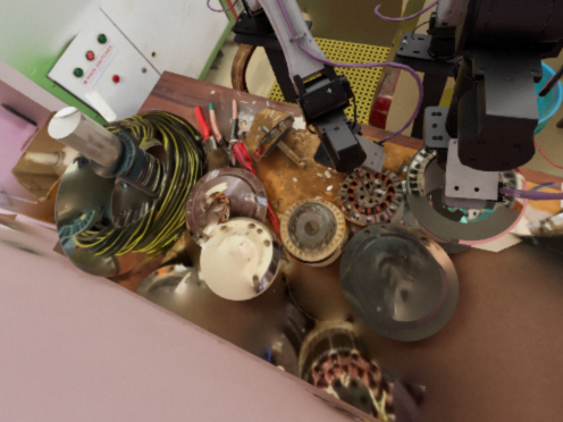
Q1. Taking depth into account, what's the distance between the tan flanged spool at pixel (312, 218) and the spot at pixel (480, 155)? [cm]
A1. about 39.3 cm

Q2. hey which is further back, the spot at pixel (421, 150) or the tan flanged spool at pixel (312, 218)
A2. the tan flanged spool at pixel (312, 218)

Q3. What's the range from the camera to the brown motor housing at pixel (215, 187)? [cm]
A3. about 75.8 cm

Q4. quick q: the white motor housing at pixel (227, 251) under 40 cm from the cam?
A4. no

